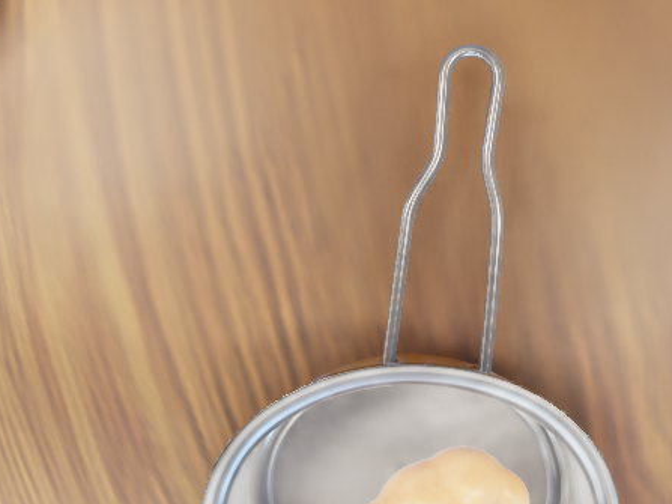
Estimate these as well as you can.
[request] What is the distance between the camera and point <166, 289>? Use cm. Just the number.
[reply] 14.9
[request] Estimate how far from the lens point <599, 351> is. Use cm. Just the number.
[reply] 13.6
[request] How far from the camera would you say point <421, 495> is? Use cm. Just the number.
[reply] 10.0
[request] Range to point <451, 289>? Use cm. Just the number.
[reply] 13.9
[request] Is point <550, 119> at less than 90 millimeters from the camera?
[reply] No
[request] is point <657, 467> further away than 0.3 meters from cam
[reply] No
